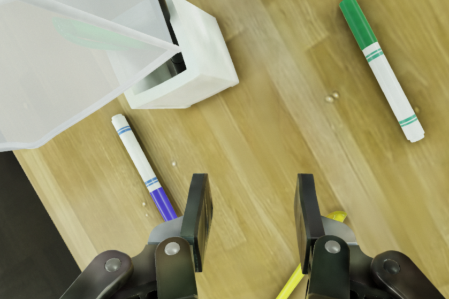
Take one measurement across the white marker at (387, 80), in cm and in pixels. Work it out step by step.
Actual size ≈ 9.2 cm
Edges: (369, 45), (418, 140)
Apparent size = √((418 - 369)² + (140 - 45)²) = 107 px
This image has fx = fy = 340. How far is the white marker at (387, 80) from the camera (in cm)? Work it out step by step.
Depth = focal length · actual size / apparent size = 340 · 9.2 / 107 = 29.2 cm
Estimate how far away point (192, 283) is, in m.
0.104
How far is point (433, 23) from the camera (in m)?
0.288
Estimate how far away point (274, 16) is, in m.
0.322
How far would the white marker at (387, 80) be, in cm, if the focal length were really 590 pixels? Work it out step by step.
Depth = focal length · actual size / apparent size = 590 · 9.2 / 107 = 50.7 cm
